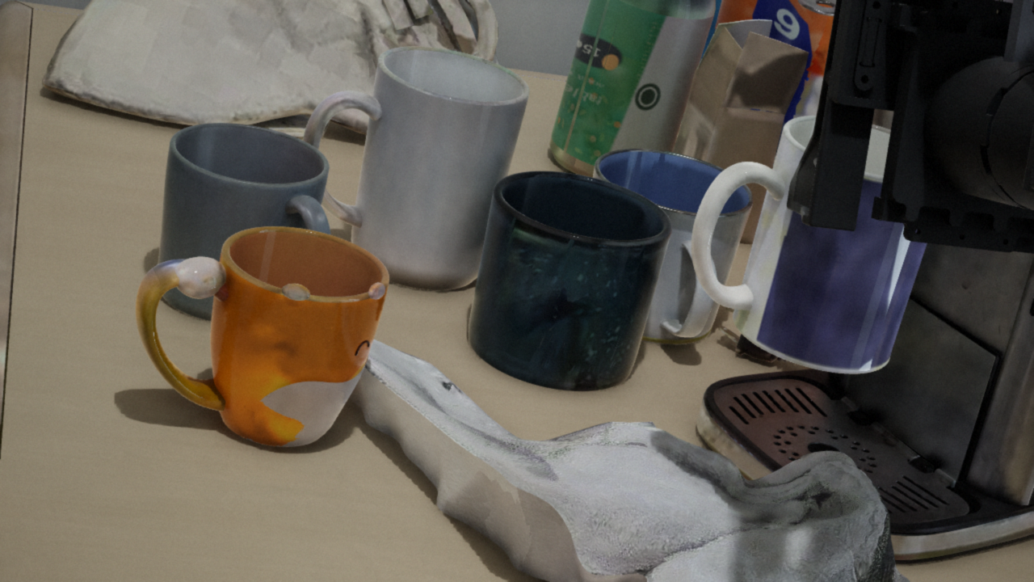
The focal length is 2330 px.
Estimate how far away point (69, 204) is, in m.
1.403
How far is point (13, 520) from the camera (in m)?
1.066
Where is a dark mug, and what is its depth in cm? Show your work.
Location: (529, 291)
Opposite edges: (480, 260), (651, 303)
Span in the image = sqrt((651 - 480)**2 + (303 - 260)**2) = 176 px
Actual span ~ 9.9 cm
Depth = focal length * actual span / span in the image = 2330 * 9.9 / 176 = 131.1 cm
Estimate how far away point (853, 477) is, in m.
1.087
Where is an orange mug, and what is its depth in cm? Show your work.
Location: (266, 325)
Opposite edges: (138, 289), (366, 361)
Span in the image = sqrt((366 - 138)**2 + (361 - 289)**2) = 239 px
Actual span ~ 11.9 cm
Depth = focal length * actual span / span in the image = 2330 * 11.9 / 239 = 116.0 cm
